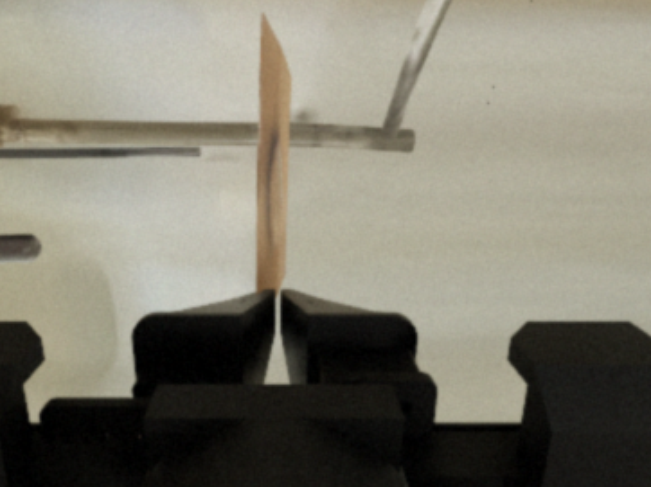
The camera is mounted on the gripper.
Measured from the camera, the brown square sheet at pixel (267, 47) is 0.159 metres away.
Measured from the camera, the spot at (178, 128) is 0.289 metres away.
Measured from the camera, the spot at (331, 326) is 0.121 metres away.
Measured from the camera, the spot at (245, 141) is 0.297 metres away.
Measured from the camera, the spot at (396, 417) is 0.088 metres away.
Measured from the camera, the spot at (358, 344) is 0.124 metres away.
